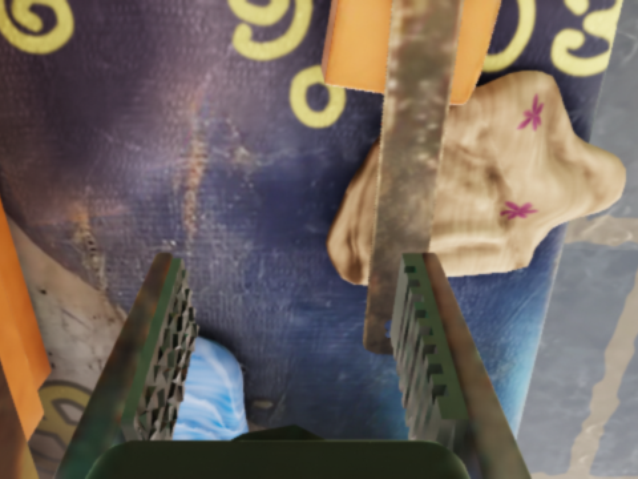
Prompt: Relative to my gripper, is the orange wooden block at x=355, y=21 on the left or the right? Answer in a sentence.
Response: Horizontally, the orange wooden block at x=355, y=21 is offset from the gripper to the right.

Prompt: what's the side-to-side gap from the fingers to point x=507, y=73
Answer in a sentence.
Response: Taken left-right from the claw, point x=507, y=73 is located 90mm right.

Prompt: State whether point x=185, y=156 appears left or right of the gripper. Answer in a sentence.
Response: Relative to my fingers, point x=185, y=156 is on my left.

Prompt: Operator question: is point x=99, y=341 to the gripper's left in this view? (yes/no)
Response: yes

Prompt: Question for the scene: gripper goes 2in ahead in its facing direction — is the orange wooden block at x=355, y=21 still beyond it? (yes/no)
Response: yes

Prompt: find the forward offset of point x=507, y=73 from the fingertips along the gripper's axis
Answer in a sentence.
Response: In the gripper's forward direction, the gap from the tips to point x=507, y=73 measures 139mm.

